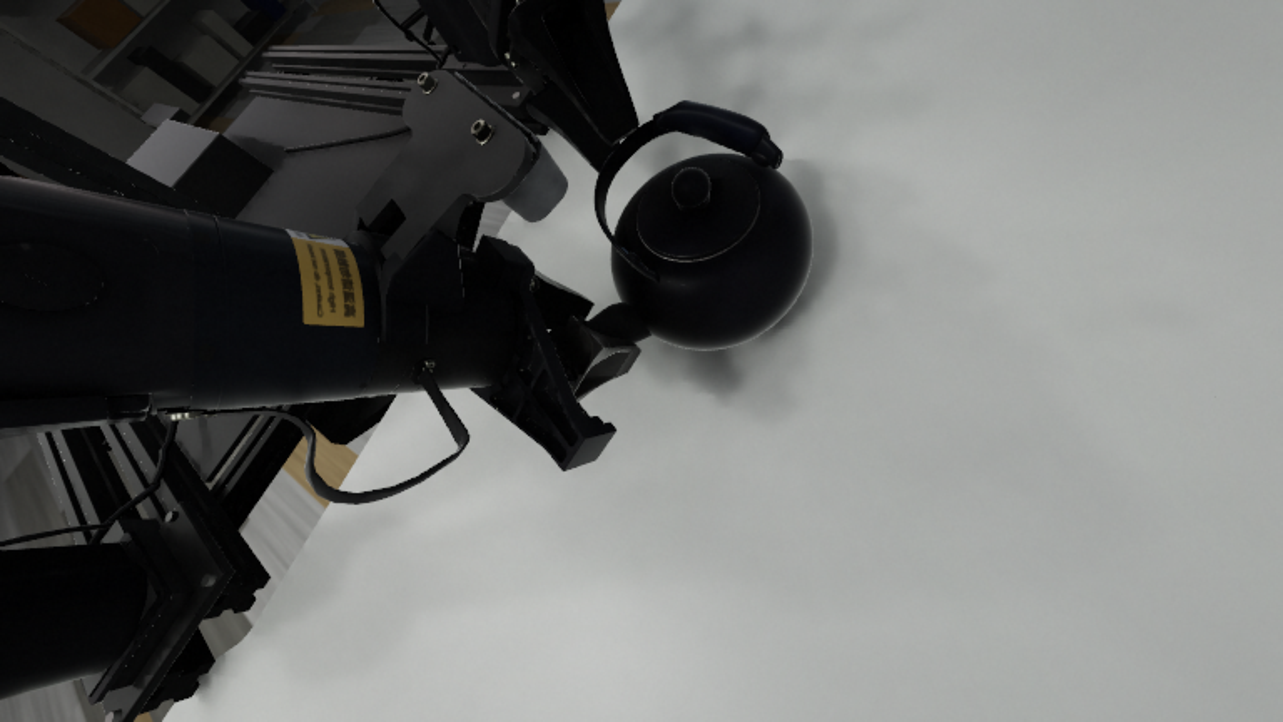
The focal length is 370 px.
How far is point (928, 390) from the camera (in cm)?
22.9
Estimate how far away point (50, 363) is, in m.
0.077
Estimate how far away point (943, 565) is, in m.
0.198
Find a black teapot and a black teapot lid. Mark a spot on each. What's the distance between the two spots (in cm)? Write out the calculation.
Black teapot: at (772, 284), depth: about 21.0 cm
Black teapot lid: at (712, 206), depth: about 21.1 cm
Difference in the image plane: about 5.6 cm
Depth difference = 21.1 - 21.0 = 0.1 cm
Straight-line distance = sqrt(difference in the image plane^2 + depth difference^2) = sqrt(5.6^2 + 0.1^2) = 5.6 cm
